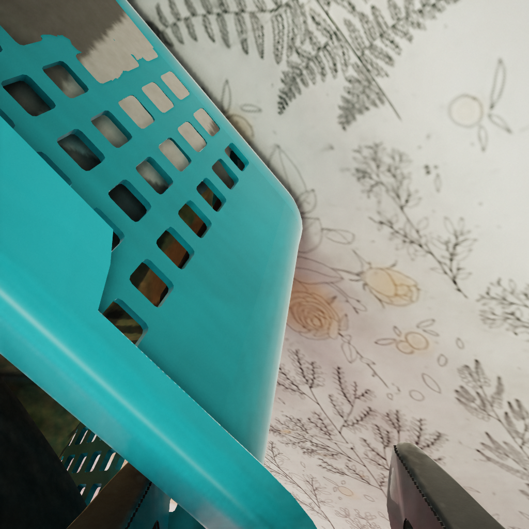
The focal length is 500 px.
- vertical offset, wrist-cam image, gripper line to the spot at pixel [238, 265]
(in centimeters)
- Moving 3.4 cm up aligns it.
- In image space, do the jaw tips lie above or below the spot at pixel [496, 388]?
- The jaw tips appear below the spot at pixel [496, 388] in the picture.
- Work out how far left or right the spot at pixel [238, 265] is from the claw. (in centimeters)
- Estimate: 0.9 cm to the left.
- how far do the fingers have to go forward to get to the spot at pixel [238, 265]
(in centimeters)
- 2.6 cm along the approach axis.
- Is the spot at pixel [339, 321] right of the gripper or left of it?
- Right!
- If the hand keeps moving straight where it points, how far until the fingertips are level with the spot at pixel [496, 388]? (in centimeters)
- Still 6.7 cm.
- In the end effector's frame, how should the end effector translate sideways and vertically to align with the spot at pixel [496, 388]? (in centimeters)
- The alignment correction needed for the spot at pixel [496, 388] in the gripper's own frame is 8.0 cm to the right and 3.3 cm down.
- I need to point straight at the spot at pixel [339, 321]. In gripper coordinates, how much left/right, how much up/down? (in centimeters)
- Move 2.6 cm to the right and 1.7 cm down.
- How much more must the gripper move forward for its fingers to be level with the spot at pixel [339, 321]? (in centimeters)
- 8.8 cm.
